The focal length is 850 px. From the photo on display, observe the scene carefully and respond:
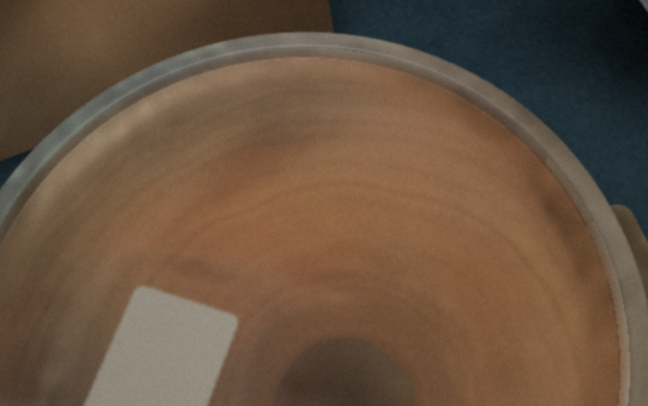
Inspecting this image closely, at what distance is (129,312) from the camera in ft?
0.341

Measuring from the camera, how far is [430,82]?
116 mm

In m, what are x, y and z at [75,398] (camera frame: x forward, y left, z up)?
(0.100, 0.029, -0.022)

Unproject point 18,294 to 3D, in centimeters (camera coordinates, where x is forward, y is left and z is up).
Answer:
(10.6, 3.7, -1.1)

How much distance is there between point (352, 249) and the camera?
0.106 metres

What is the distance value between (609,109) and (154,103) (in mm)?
137

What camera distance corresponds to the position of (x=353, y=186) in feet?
0.360

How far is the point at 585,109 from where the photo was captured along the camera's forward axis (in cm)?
21.4

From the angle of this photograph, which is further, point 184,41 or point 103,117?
point 184,41

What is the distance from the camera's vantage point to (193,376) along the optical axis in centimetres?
10.0

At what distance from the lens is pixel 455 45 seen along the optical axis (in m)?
0.224

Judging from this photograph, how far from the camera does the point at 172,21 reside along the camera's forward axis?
19.9 cm

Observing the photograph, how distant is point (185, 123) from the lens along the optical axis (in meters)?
0.115

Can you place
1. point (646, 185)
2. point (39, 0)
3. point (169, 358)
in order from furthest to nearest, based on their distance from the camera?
point (646, 185)
point (39, 0)
point (169, 358)

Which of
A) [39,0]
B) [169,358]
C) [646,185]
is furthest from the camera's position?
[646,185]

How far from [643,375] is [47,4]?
0.141 meters

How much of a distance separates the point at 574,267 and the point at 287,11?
125 mm

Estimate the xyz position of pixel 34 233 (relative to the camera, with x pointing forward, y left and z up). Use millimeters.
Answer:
(109, 36, -4)

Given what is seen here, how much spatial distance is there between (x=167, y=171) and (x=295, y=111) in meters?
0.019

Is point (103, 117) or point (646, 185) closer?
point (103, 117)

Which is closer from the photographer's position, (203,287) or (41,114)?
(203,287)

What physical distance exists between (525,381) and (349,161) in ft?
0.116
